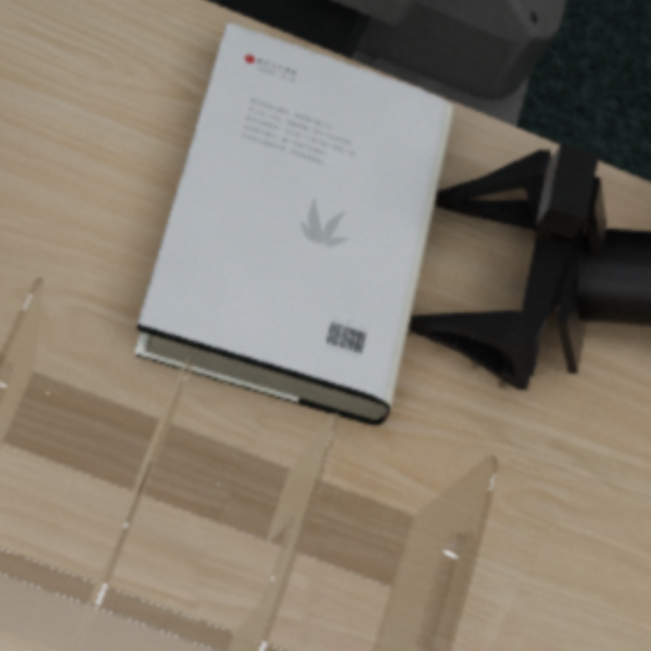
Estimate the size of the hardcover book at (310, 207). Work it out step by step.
True size ≈ 21.3 cm
Edges: (256, 391), (353, 65)
Size in the image = √((353 − 256)² + (391 − 65)²) = 340 px
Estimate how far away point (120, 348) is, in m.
0.845
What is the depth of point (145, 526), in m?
0.814
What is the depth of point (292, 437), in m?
0.858
